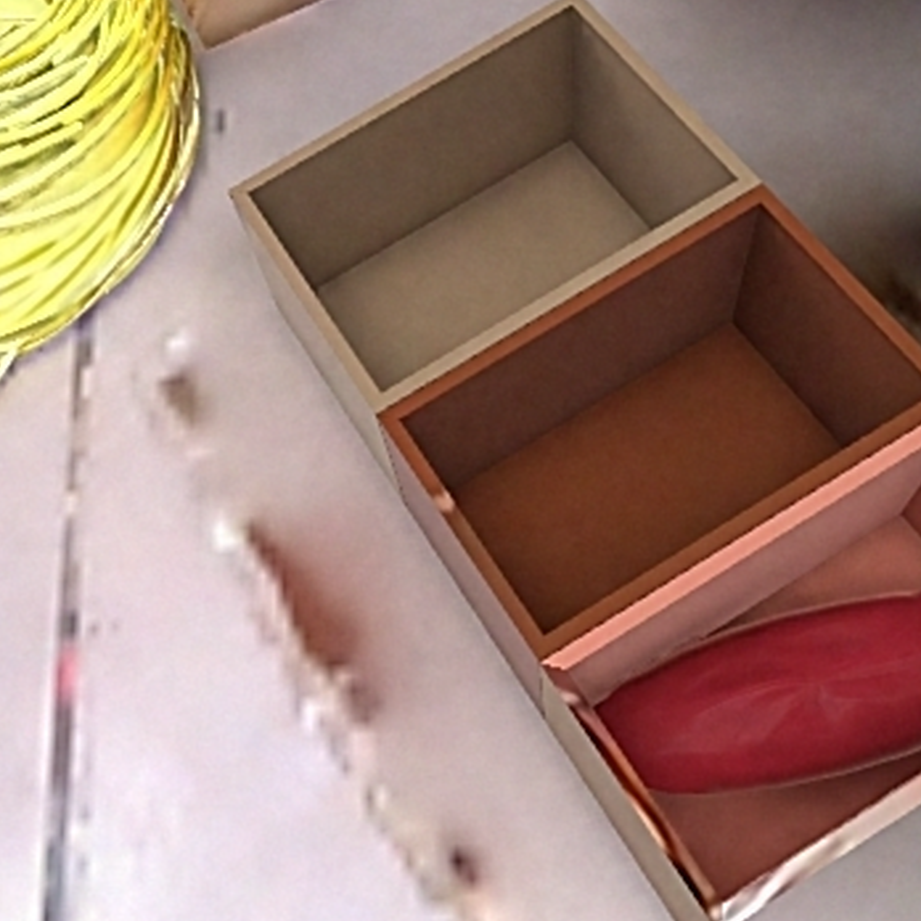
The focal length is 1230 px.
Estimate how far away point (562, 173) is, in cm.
58.4
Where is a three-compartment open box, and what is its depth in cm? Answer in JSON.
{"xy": [694, 488], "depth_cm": 50.6}
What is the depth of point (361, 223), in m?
0.557
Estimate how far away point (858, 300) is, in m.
0.430
